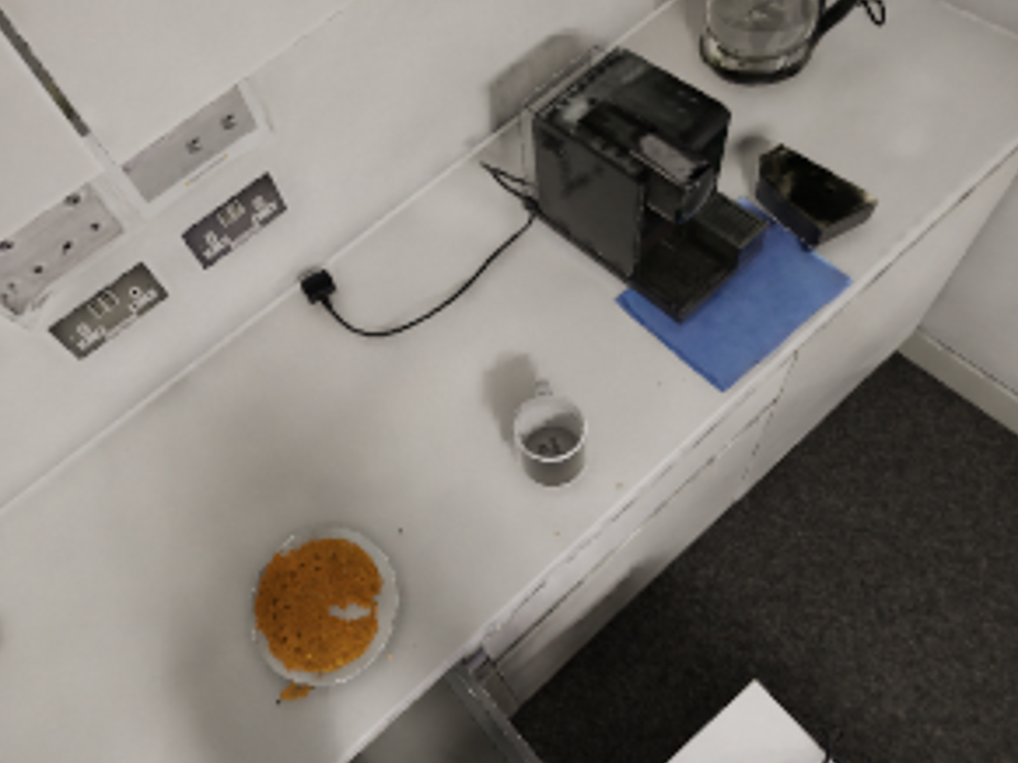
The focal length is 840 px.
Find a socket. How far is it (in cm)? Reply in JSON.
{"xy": [201, 239], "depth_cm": 113.9}
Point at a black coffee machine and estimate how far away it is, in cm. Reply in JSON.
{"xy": [613, 120], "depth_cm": 105.5}
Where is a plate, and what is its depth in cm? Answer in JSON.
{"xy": [369, 596], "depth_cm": 105.6}
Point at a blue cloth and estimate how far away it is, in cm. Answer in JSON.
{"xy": [732, 351], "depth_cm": 113.3}
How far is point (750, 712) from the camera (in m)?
1.041
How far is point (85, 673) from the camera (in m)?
1.080
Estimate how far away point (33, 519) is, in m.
1.210
